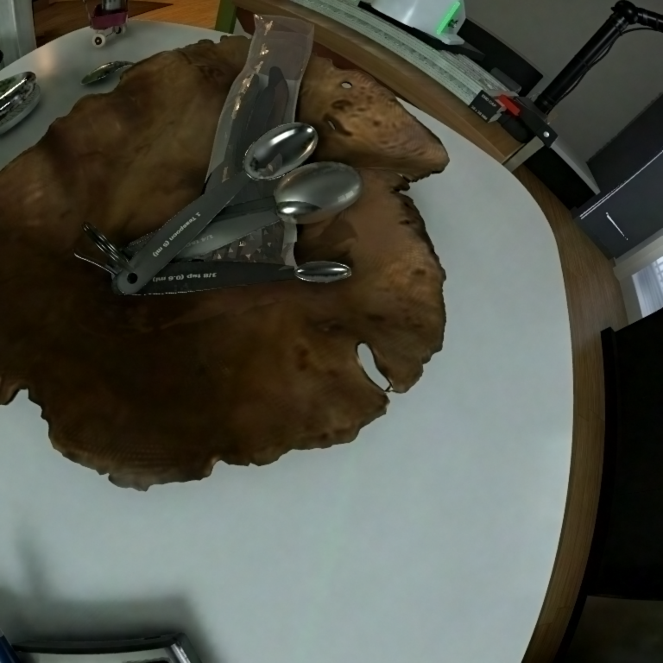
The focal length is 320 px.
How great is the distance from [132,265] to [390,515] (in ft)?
0.541

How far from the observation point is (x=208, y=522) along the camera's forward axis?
4.52 inches

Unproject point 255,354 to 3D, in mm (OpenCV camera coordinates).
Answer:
(-27, 8, 114)

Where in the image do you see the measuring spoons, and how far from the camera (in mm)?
[221, 227], 134 mm

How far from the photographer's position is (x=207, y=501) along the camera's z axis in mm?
118

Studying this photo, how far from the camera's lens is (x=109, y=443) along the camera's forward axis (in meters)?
0.073

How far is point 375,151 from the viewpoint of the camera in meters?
0.194

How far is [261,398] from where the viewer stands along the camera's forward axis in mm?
100

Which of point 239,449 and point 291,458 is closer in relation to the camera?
point 239,449

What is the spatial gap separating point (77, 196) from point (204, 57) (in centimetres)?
14.6

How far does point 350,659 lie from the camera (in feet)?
0.338

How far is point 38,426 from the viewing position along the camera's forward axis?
0.100 m

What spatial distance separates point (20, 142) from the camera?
139 mm

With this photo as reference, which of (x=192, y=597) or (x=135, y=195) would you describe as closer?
(x=192, y=597)

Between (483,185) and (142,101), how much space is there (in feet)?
1.067

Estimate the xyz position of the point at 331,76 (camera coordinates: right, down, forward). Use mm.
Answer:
(0, -194, 193)

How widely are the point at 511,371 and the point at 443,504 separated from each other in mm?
109

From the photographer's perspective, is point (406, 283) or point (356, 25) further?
point (356, 25)
